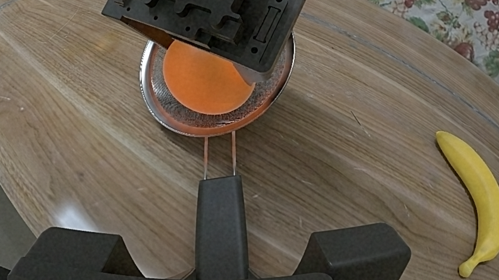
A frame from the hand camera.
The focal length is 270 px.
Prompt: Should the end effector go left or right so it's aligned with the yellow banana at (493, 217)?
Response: right

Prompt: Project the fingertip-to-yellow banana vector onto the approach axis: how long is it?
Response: 1.1 centimetres

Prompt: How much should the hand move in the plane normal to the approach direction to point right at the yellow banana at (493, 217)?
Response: right 27.8 centimetres; down 1.6 centimetres

